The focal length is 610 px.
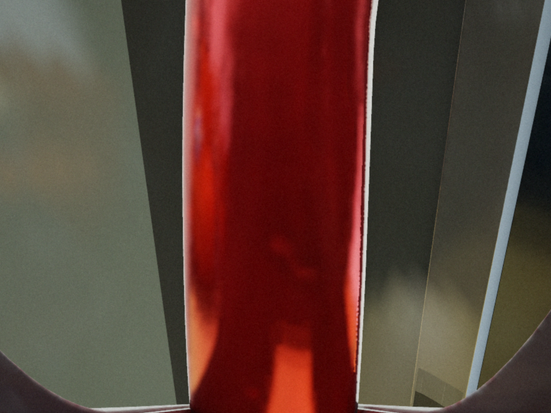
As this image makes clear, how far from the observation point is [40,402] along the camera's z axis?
0.142 feet

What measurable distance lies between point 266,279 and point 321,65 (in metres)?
0.026

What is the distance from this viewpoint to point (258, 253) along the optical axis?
73mm

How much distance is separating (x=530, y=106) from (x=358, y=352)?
0.179 ft

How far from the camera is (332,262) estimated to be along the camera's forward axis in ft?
0.241

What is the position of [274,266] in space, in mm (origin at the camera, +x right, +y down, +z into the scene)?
(0, 7, 73)

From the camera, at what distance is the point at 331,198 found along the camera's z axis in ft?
0.230

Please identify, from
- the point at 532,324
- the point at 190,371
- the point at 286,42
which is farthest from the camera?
the point at 532,324

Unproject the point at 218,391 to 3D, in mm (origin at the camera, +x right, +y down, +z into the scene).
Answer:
(-8, 26, 85)

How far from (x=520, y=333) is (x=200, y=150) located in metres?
0.082

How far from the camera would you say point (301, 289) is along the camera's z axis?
0.074 metres

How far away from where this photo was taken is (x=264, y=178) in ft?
0.226

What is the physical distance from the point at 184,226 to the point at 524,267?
6.8 cm

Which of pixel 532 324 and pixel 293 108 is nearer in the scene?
pixel 293 108

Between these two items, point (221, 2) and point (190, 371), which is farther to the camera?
point (190, 371)

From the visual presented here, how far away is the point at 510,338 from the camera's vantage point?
12.2 centimetres

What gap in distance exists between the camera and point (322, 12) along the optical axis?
0.063 metres

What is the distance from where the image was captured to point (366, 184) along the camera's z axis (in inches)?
2.90

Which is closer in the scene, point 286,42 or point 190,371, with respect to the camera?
point 286,42

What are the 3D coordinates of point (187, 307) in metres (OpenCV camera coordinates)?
(-0.012, 0.014, 0.084)

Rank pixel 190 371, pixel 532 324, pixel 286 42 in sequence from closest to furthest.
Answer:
pixel 286 42, pixel 190 371, pixel 532 324

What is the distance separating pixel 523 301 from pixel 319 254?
6.3 centimetres

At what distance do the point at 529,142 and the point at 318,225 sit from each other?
0.051 meters
